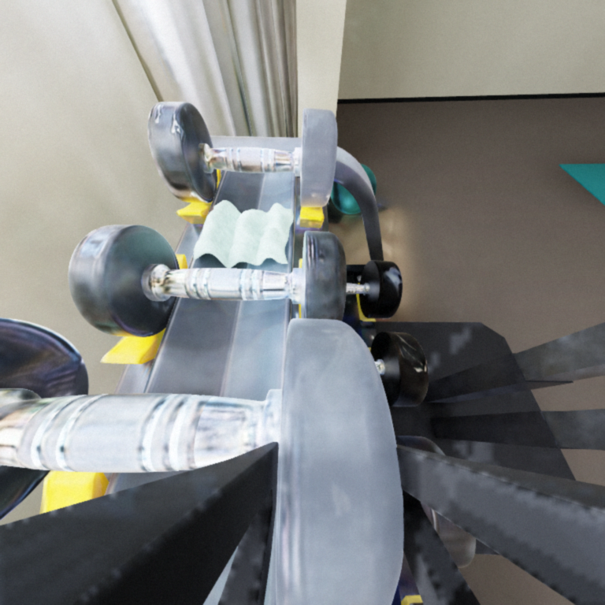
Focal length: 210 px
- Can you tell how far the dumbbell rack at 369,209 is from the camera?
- 530 millimetres.
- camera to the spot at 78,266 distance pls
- 159 millimetres.
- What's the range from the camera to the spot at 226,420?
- 94 millimetres.
